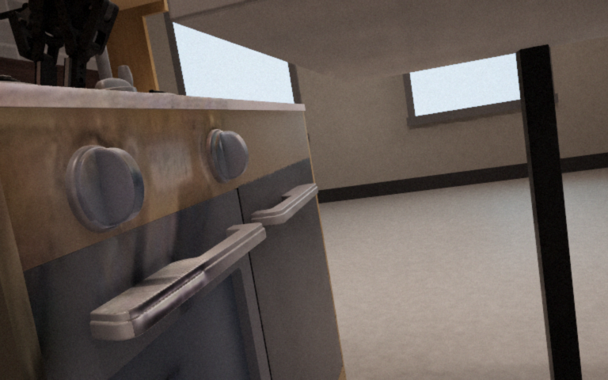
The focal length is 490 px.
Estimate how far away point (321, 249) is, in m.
0.883
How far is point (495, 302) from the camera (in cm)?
138.2
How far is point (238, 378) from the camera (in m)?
0.503
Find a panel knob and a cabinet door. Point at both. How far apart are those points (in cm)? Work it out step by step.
Panel knob: pixel (115, 173), depth ≈ 29.5 cm
Cabinet door: pixel (289, 276), depth ≈ 67.6 cm
Difference in the image plane ≈ 15.9 cm
Depth difference = 67.6 - 29.5 = 38.1 cm
Straight-line distance = √(difference in the image plane² + depth difference²) = √(15.9² + 38.1²) = 41.3 cm
